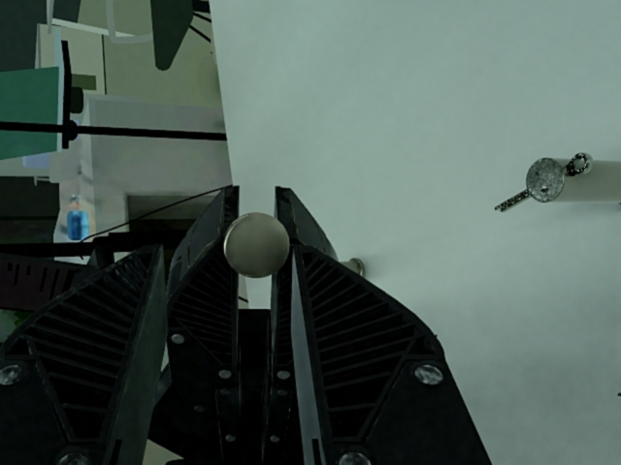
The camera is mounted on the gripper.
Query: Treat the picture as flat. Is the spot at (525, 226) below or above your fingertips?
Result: above
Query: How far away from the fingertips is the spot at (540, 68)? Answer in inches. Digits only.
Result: 10.5
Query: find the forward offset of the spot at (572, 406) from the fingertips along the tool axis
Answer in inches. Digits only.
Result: 4.2
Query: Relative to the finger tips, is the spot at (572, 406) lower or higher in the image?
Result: lower
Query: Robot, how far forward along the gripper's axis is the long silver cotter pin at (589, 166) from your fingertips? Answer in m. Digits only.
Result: 0.099
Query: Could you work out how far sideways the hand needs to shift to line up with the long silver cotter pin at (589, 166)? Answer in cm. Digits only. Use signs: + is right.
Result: 13.9
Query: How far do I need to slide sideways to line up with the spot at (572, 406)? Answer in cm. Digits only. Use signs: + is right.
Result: 17.6
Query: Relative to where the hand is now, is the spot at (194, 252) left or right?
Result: left
